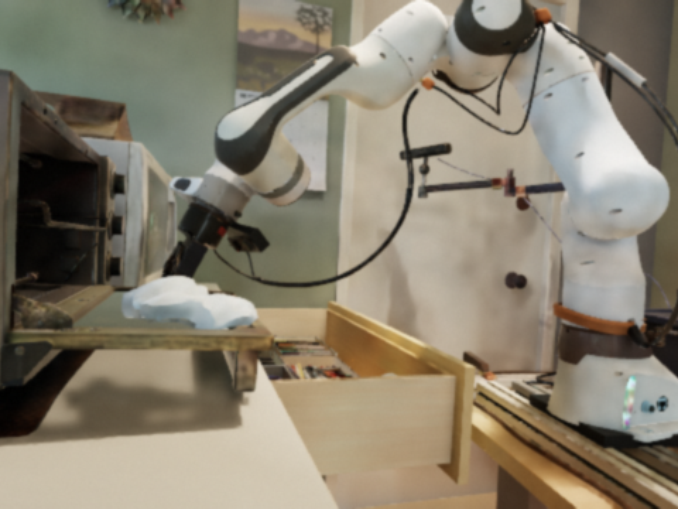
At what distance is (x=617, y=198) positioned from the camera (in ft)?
1.99

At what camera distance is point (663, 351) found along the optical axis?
31.58 inches

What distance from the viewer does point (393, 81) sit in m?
0.72

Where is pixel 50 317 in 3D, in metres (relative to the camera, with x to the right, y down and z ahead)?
(-0.213, 0.046, 0.335)

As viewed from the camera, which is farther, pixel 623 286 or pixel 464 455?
pixel 464 455

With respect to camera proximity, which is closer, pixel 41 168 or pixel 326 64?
pixel 41 168

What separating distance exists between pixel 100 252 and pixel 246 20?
1075mm

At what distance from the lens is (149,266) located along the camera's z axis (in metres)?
0.88

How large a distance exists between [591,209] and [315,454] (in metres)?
0.54

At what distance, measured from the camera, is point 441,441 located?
791 mm

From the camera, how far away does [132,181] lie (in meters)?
0.78

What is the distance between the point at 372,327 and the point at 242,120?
2.194ft

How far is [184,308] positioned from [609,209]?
550 millimetres

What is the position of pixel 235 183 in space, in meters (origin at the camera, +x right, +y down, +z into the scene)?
(-0.174, -0.119, 0.764)

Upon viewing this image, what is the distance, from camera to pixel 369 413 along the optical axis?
748mm

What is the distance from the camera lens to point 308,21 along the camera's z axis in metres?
1.49

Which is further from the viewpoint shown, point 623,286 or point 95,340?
point 623,286
